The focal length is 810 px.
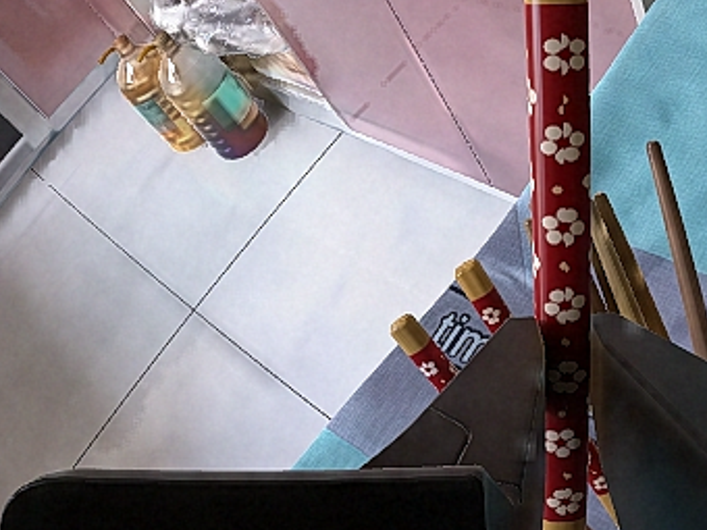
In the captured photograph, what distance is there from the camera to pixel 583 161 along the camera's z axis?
0.095m

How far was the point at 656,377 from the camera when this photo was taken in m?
0.079

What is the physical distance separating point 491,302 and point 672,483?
14.7cm

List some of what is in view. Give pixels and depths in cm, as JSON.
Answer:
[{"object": "oil bottle", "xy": [238, 121], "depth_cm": 181.4}, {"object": "wooden chopstick", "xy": [570, 88], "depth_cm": 9.1}]

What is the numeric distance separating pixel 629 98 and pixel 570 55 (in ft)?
1.403

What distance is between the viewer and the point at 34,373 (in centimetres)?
186.9

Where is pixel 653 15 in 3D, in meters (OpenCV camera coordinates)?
(0.203, -0.174, 0.513)

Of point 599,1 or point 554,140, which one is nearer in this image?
point 554,140

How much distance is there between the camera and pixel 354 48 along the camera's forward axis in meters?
1.293

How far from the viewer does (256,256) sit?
169.6 centimetres

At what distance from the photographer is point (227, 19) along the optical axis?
1.586 m

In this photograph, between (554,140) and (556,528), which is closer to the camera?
(554,140)

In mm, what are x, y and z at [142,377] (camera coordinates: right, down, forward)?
(-450, 234, 1670)

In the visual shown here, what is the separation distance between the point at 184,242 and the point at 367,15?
85.6cm

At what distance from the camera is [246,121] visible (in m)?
1.836

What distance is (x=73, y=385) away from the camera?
1769 millimetres

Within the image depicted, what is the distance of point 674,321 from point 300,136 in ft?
4.996
